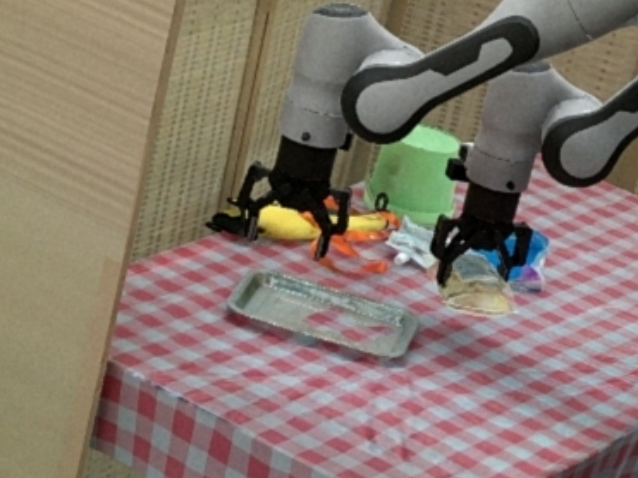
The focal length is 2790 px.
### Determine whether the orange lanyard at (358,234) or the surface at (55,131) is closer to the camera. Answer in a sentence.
Of the two, the orange lanyard at (358,234) and the surface at (55,131), the one nearest the camera is the surface at (55,131).

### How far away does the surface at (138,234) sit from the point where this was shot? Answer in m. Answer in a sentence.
The distance from the camera to the surface at (138,234) is 4.45 metres.

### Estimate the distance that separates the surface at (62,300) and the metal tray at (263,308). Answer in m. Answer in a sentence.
The vector from the surface at (62,300) to the metal tray at (263,308) has a length of 0.39 metres.

